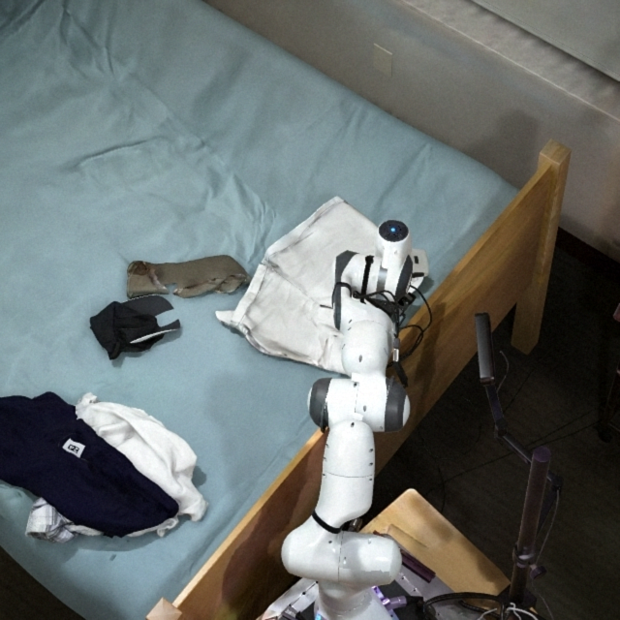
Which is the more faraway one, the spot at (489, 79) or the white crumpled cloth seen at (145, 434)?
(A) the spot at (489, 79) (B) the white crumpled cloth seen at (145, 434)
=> (A)
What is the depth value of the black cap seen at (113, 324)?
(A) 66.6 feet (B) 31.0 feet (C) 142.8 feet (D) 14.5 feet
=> (D)
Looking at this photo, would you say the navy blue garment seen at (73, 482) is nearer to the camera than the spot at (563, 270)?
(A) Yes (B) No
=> (A)
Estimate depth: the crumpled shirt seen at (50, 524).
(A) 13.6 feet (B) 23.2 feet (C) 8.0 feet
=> (A)
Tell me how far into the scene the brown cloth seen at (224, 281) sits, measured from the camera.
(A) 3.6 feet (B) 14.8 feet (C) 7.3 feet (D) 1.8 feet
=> (B)
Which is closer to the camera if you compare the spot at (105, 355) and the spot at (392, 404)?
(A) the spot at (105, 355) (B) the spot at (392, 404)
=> (B)
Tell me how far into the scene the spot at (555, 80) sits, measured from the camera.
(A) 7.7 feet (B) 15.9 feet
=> (B)
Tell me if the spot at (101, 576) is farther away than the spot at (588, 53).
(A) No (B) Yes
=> (A)
